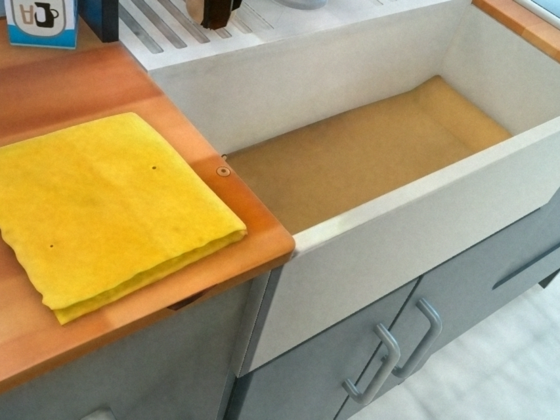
distance camera the yellow cloth at pixel (95, 230)
I need it in cm. 28.8cm.
I'd like to know the distance between point (479, 165) and the yellow cloth at pixel (95, 230). I need it in cm. 25.5cm.
Depth to point (163, 107), please. I need it in cm. 37.2cm.
depth check: point (276, 128) vs point (479, 165), which is farther Point (276, 128).
checking depth order, point (395, 199) or point (438, 240) nearer the camera? Point (395, 199).
So how far is point (270, 356) from point (438, 240), in cm? 15.6cm.
